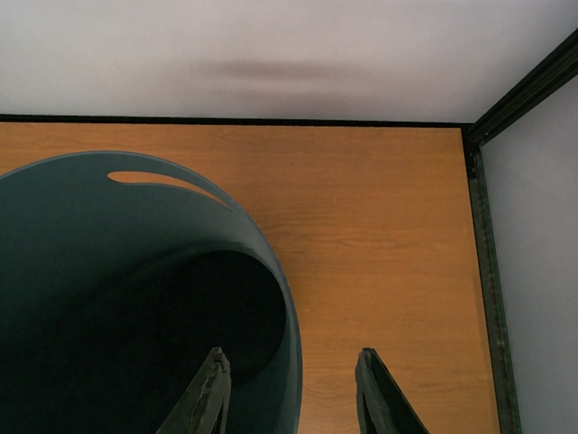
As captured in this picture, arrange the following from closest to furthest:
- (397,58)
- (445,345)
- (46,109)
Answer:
(397,58), (445,345), (46,109)

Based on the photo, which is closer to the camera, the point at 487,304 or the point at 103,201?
the point at 103,201

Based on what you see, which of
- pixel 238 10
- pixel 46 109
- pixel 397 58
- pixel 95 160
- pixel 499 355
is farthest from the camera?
pixel 46 109

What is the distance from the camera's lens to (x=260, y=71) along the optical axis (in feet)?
1.313

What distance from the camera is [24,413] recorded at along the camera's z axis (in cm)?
20.5

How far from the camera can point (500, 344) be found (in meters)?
0.433

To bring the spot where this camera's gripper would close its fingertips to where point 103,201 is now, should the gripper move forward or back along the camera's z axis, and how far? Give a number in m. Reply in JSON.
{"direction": "forward", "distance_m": 0.102}

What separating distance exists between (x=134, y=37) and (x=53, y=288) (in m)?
0.308

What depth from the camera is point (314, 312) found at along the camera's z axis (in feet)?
1.339

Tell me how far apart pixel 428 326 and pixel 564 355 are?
6.13 inches

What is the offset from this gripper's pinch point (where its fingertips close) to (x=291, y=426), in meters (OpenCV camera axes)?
(0.001, 0.039, 0.018)

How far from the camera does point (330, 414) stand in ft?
1.231

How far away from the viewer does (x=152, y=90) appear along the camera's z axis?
1.469 ft

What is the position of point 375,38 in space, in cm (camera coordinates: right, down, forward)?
(10.4, -21.6, 33.9)

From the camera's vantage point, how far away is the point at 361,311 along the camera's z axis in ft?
1.334

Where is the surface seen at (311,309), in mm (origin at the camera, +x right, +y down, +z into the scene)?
(32, 135, 409)

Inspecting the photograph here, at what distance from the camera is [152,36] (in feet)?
1.148

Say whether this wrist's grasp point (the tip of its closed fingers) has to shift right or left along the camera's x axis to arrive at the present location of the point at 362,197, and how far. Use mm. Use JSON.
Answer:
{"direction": "right", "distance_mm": 117}

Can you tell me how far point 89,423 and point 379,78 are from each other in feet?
1.667

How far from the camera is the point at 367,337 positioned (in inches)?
15.65

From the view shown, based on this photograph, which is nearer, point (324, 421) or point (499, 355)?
point (324, 421)

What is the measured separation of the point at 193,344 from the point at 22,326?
0.212 meters

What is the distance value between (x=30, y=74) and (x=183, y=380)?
1.656ft

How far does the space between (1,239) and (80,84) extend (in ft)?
1.216

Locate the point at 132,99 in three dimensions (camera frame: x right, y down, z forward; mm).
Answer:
(-263, -199, 472)

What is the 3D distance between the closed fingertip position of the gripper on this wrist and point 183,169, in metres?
0.111

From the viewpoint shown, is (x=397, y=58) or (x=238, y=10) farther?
(x=397, y=58)
